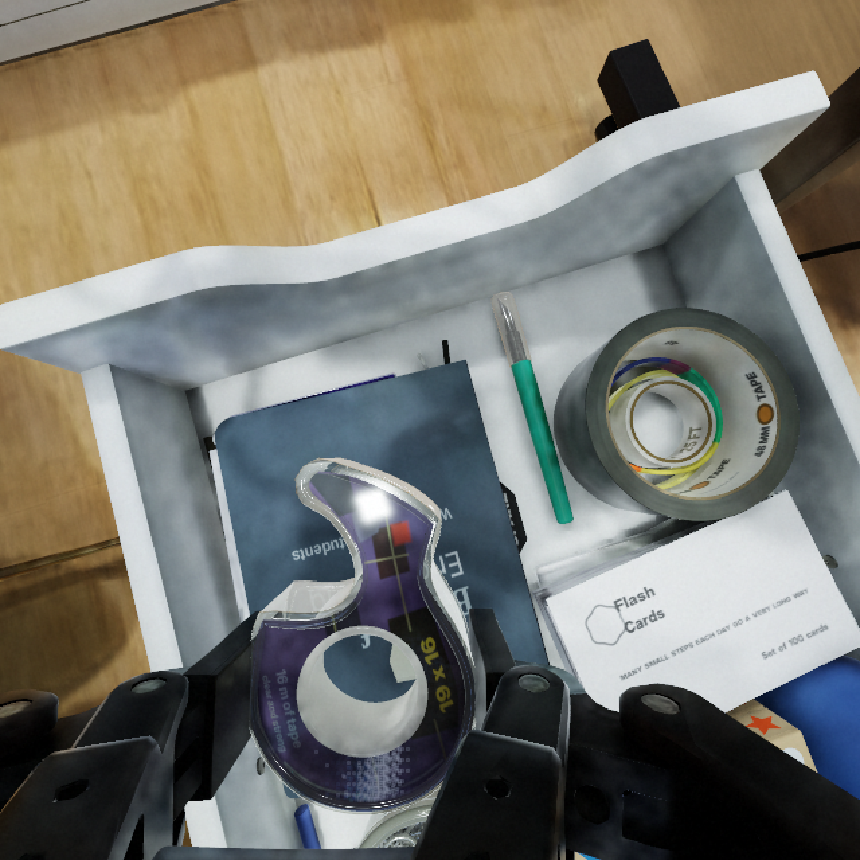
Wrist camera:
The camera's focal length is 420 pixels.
left or right for the green craft knife at [526, 394]
Answer in a sentence.

For the green craft knife at [526, 394], it's right.

Give me the fingertip distance to the flash card holder. No need to be exact. Tell me briefly.

Looks like 15 centimetres.

To center the gripper's aim on the green craft knife at [526, 394], which vertical direction in the camera picture? Tell me briefly.

Needs to go up.

Camera-to-green craft knife at [526, 394] range? No need to be exact. Tell me briefly.

Roughly 23 centimetres.

